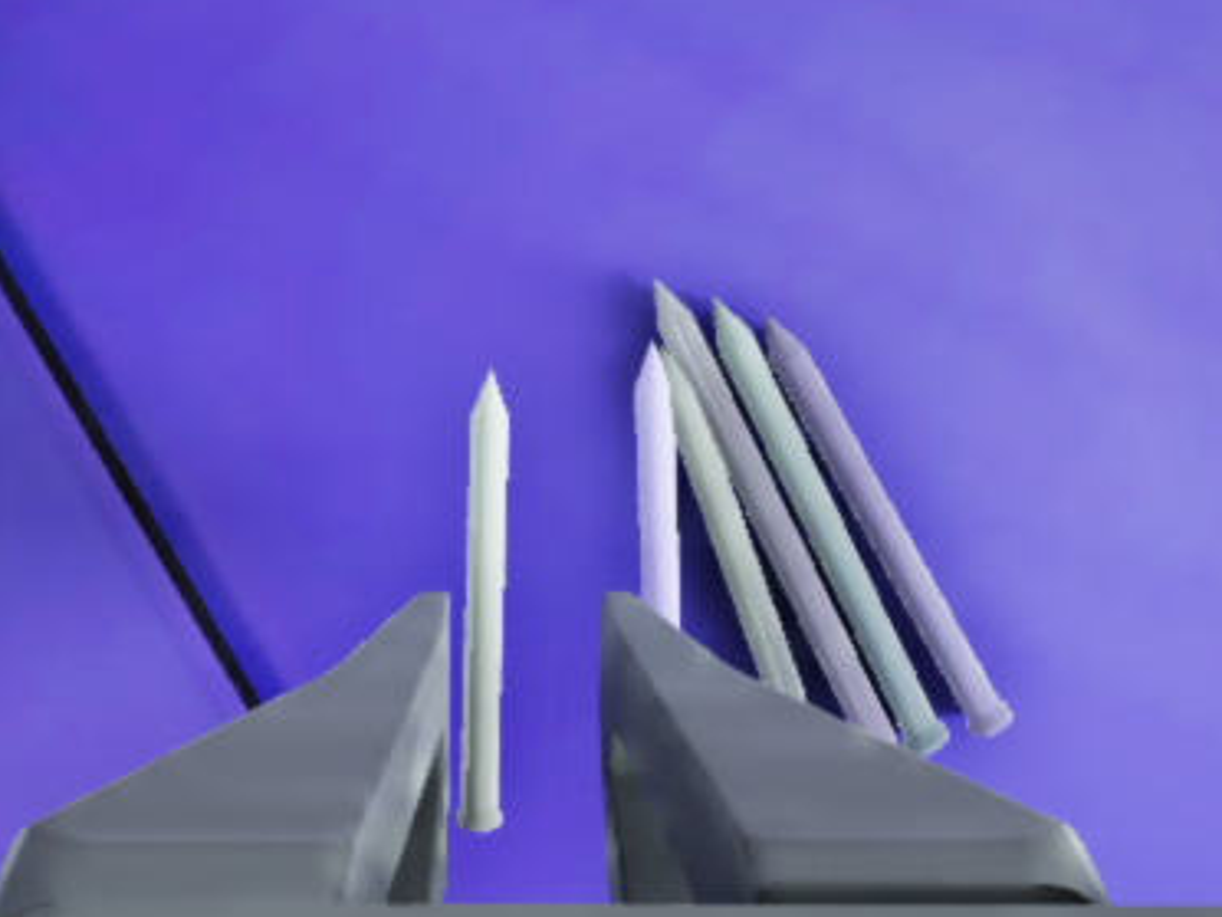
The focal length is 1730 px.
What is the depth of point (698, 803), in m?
0.109
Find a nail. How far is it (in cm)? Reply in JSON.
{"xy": [484, 744], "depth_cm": 18.7}
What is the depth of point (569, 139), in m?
0.180
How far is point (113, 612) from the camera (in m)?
0.189
